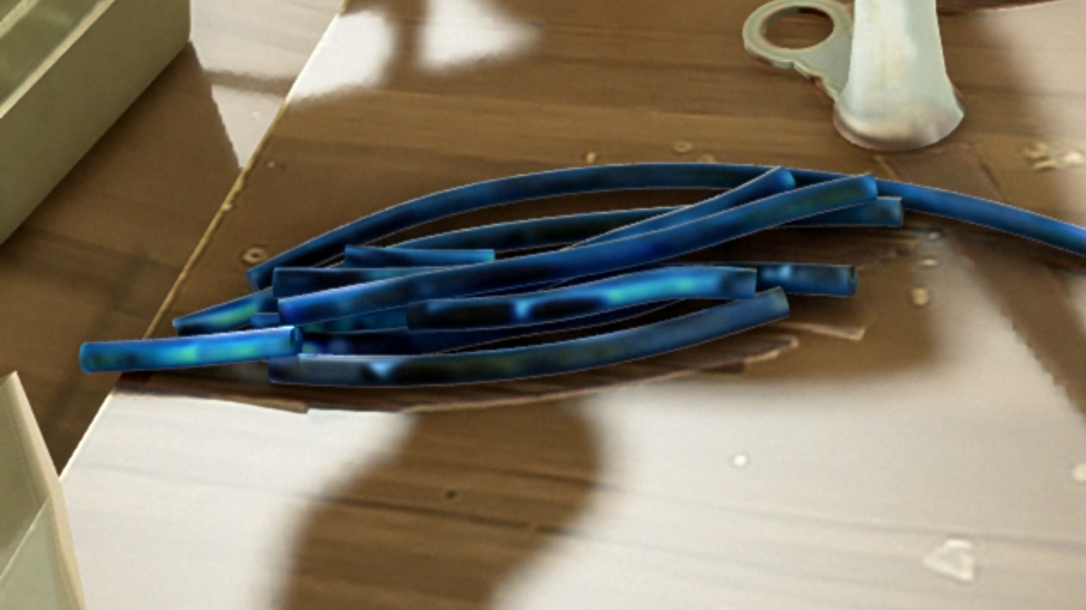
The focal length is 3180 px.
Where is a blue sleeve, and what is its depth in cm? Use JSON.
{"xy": [712, 323], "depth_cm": 56.9}
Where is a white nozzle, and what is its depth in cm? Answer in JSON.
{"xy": [909, 87], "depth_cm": 60.5}
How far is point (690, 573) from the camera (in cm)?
52.7
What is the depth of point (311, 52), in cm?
68.0
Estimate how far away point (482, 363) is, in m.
0.567
